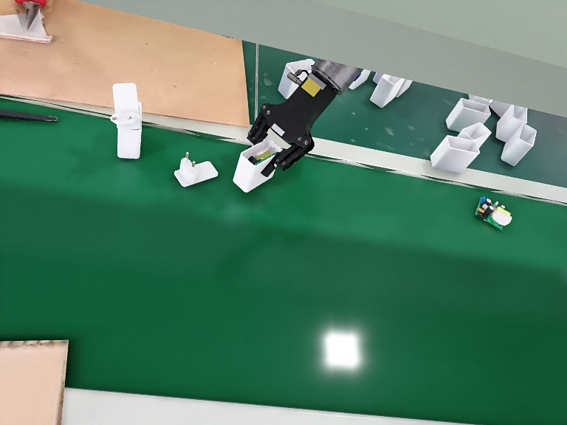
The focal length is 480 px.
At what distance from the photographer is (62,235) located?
0.587 metres

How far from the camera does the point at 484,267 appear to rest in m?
0.747

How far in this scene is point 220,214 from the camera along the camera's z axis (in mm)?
671

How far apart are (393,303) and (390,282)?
0.106 ft

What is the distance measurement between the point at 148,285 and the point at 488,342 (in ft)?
1.500

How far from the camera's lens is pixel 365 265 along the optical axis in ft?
2.248

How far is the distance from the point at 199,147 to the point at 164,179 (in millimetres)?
88

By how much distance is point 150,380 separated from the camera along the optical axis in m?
0.512

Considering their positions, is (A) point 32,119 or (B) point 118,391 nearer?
(B) point 118,391

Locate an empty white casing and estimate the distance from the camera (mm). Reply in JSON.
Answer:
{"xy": [480, 132], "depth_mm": 890}

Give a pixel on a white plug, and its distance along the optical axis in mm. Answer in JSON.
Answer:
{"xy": [187, 175], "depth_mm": 673}

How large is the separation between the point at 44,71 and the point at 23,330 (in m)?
0.418

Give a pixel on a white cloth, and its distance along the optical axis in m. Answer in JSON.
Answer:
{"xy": [36, 33], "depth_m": 0.781}

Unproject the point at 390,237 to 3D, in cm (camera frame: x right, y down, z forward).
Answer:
(16.2, 3.8, 73.2)

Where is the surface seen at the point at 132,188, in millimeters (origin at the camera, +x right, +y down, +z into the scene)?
(-205, -33, 658)

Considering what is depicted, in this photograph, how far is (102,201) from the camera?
24.87 inches

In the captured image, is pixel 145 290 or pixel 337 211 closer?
pixel 145 290

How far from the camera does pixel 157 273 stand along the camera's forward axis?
0.590 m

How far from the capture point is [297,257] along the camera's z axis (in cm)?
66.2

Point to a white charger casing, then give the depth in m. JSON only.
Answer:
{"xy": [249, 178], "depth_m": 0.664}

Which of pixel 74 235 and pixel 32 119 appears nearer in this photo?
pixel 74 235

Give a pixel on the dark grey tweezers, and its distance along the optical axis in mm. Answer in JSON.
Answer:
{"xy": [6, 113], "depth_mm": 666}
